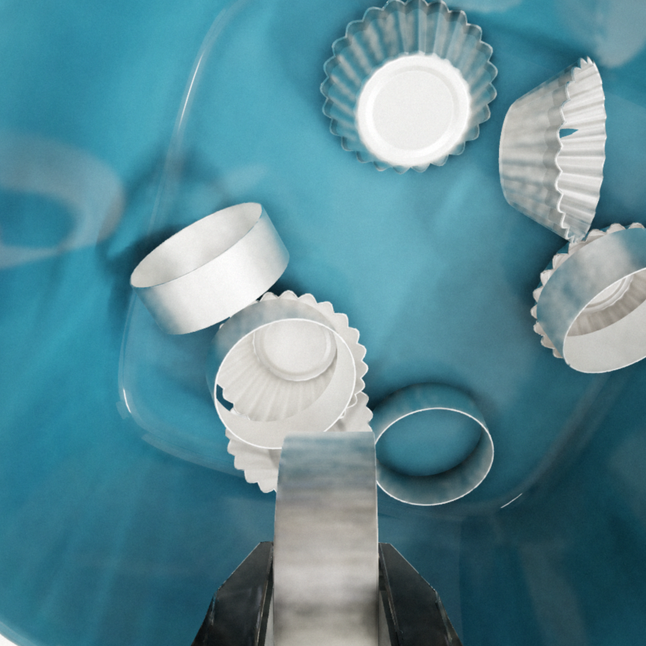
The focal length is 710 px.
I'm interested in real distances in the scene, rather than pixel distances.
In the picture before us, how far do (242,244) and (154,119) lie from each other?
4.9cm

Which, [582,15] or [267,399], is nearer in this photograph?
[582,15]

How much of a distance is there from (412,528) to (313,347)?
3.73 inches

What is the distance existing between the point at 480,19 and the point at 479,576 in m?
0.210

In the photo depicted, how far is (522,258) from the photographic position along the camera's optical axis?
25.1 centimetres

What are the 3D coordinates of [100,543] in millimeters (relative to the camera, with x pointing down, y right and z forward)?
(76, -77, 244)

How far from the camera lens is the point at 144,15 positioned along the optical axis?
0.180m

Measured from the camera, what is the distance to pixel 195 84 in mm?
218

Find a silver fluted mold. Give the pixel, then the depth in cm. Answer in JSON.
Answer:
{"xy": [535, 123], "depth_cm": 19.7}

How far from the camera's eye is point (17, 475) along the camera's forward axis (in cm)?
22.3

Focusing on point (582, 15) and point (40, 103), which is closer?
point (40, 103)

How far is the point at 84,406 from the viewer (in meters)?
0.252

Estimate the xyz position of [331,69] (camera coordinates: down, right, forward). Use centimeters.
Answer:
(-7.6, 0.2, 21.1)

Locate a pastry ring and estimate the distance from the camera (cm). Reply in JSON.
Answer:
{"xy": [560, 301], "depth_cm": 21.9}

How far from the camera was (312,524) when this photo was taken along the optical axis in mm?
118

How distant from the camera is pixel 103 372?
25.7 centimetres

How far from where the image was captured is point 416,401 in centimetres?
26.3

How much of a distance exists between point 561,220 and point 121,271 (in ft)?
0.462

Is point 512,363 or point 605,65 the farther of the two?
point 512,363
